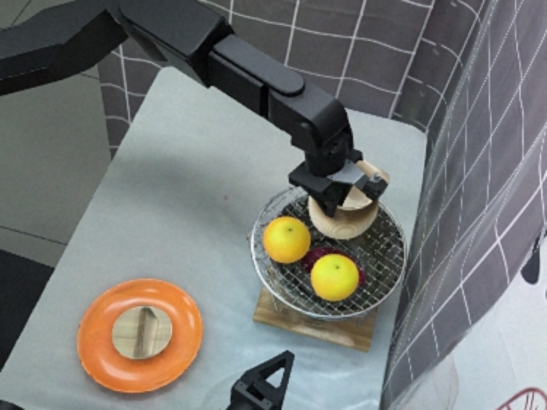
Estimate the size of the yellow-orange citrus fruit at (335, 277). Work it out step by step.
Physical size ≈ 7.3 cm
Edge pixels: (311, 277), (358, 277)
Size in pixels = 358 − 311 = 47 px
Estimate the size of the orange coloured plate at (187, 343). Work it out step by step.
Physical size ≈ 19.9 cm
Edge pixels: (95, 380), (184, 291)
Size in pixels = √((184 − 95)² + (380 − 291)²) = 126 px
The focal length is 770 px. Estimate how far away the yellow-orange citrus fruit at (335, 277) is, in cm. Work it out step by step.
Depth = focal length × physical size / size in pixels = 770 × 7.3 / 47 = 119.6 cm
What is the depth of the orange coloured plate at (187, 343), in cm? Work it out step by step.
Depth = focal length × physical size / size in pixels = 770 × 19.9 / 126 = 121.6 cm
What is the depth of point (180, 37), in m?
1.098
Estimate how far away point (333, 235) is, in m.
1.228
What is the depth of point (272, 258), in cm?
126.3
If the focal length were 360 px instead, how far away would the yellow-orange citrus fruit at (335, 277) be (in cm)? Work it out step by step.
Depth = focal length × physical size / size in pixels = 360 × 7.3 / 47 = 55.9 cm
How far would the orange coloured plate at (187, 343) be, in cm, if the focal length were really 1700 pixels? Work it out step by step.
Depth = focal length × physical size / size in pixels = 1700 × 19.9 / 126 = 268.5 cm
